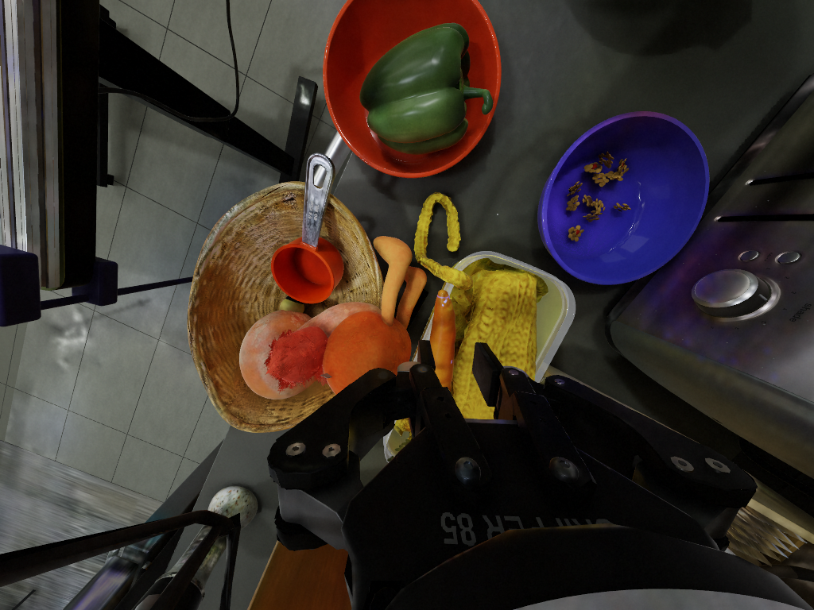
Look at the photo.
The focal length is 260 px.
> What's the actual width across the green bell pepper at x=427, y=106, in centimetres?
8.9 cm wide.
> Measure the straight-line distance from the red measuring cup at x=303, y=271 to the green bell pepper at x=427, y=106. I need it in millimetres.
Roughly 185 mm in a straight line.
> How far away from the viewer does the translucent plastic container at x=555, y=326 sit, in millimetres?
The translucent plastic container at x=555, y=326 sits about 240 mm away.
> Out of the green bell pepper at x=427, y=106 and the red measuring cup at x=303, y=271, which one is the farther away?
The red measuring cup, it's more distant.
